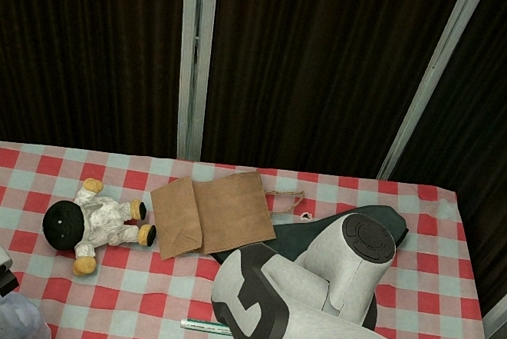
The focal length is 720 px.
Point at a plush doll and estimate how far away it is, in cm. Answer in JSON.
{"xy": [63, 221], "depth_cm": 121.7}
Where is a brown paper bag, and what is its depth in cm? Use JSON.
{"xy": [215, 225], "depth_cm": 133.3}
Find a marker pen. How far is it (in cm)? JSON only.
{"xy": [197, 325], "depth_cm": 107.3}
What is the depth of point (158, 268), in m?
1.280
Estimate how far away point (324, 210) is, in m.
1.401
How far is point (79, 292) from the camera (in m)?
1.233
